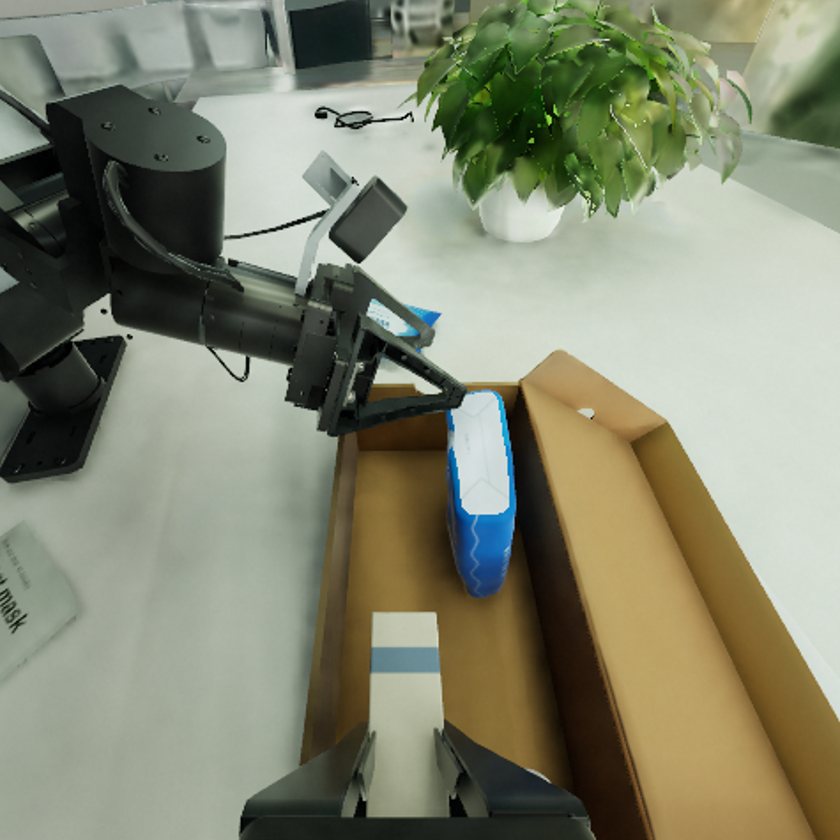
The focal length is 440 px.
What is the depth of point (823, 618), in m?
0.315
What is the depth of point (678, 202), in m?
0.810
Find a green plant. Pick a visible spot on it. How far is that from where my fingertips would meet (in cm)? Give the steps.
Where the fingertips would meet: pixel (405, 745), depth ≈ 15.6 cm
Green plant: pixel (603, 121), depth ≈ 48.8 cm
Ahead = object depth − fingertip depth = 48.8 − 15.6 = 33.2 cm
Right of the fingertips ≈ 23.0 cm
Down from the fingertips ≈ -41.5 cm
Distance = √(ahead² + right² + down²) = √(33.2² + 23.0² + (-41.5)²) = 57.9 cm
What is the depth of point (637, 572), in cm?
29.1
